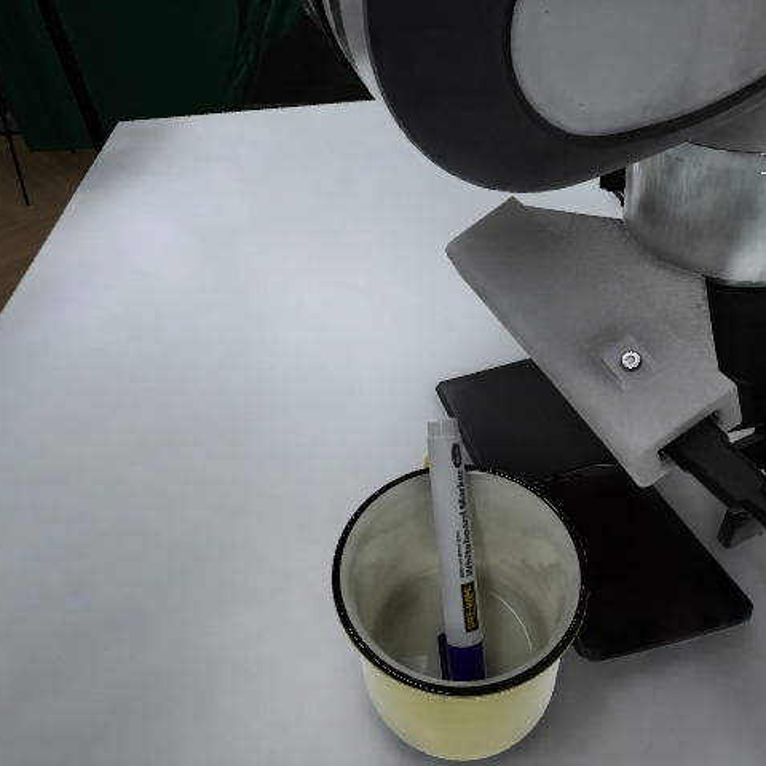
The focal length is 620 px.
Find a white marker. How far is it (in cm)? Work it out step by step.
Pixel: (449, 455)
Edges: (442, 418), (465, 645)
Span in the image = √((465 - 442)² + (645 - 418)²) = 228 px
Physical span ≈ 9.3 cm
Distance = focal length × physical span / span in the image = 620 × 9.3 / 228 = 25.3 cm
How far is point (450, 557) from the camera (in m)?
0.255
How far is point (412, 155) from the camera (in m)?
0.720
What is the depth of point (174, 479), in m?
0.384
